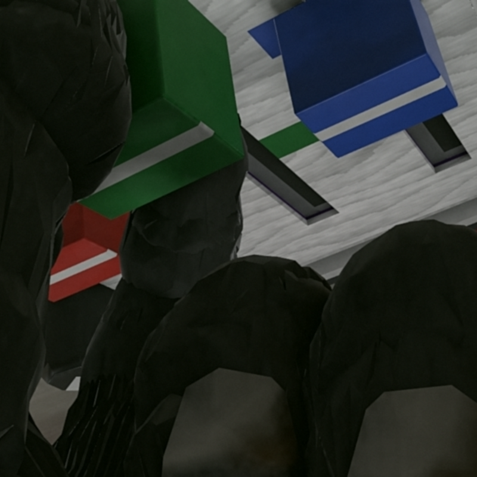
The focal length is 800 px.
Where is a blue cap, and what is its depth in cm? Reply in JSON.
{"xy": [390, 70], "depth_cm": 12.8}
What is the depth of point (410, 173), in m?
0.206
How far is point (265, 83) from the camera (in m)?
0.163
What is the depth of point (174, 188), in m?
0.112
